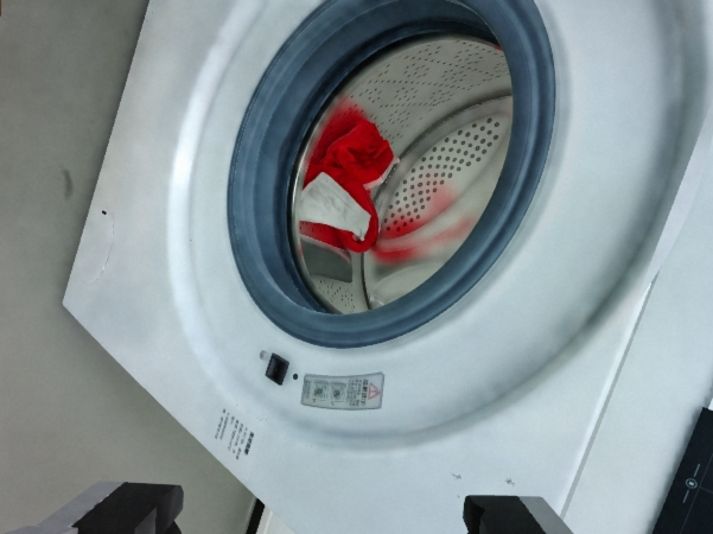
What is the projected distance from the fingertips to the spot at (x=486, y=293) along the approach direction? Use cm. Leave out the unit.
18.4
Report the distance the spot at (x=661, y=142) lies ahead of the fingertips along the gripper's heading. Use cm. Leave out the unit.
13.6
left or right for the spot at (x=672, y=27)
right
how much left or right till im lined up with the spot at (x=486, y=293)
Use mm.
89 right
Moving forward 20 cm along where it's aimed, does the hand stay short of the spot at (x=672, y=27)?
No.
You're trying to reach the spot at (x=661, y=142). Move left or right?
right
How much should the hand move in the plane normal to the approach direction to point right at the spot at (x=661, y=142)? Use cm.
17.2 right, 12.5 up
